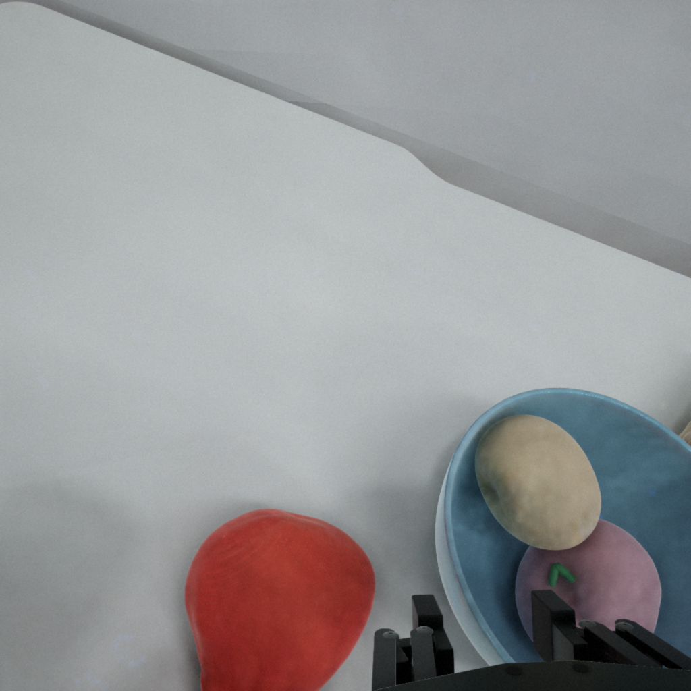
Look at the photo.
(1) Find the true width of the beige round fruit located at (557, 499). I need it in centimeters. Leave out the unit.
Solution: 5.2
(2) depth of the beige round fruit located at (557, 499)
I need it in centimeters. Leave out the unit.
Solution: 24.3
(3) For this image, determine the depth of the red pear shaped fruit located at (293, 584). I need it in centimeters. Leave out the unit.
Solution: 21.8
